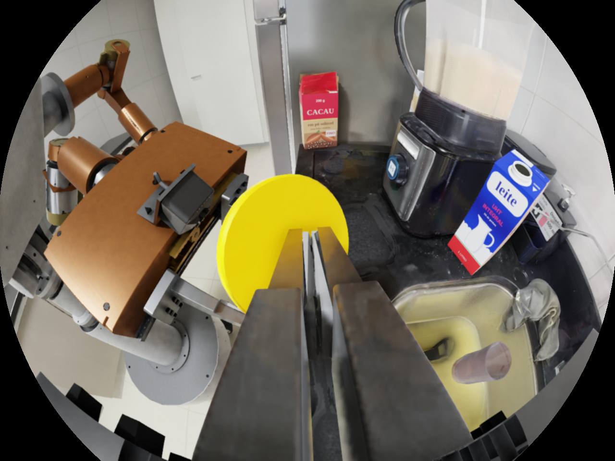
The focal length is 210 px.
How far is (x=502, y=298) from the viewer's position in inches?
11.04

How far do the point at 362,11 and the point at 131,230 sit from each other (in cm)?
57.0

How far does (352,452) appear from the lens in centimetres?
1.4

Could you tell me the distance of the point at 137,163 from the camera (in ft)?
0.381

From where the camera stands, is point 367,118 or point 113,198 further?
point 367,118

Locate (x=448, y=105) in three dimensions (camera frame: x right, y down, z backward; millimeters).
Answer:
(183, -161, -199)

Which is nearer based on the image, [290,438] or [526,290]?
[290,438]

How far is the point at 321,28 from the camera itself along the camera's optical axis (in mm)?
327

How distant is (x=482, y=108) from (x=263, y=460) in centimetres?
32.4

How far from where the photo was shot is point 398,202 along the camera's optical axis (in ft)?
1.119

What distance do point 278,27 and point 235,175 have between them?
46.1cm

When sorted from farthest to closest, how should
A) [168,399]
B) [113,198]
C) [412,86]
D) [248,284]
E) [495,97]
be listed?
[168,399], [412,86], [495,97], [113,198], [248,284]

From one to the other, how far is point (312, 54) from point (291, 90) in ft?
0.364

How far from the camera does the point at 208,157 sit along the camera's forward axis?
140mm

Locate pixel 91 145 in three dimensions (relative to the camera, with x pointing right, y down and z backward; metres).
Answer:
(-0.197, -0.078, -0.111)

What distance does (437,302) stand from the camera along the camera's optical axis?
32.5cm

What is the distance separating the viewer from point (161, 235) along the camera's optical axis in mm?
100

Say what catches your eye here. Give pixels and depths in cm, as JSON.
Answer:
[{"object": "grey dishcloth", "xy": [531, 302], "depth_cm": 20.8}, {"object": "black kitchen utensil", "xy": [446, 350], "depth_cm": 32.9}, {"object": "pink drinking glass", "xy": [486, 361], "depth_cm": 25.6}, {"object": "red cocoa box", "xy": [319, 93], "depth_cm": 41.1}, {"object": "clear blender jar", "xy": [458, 111], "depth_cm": 19.1}]
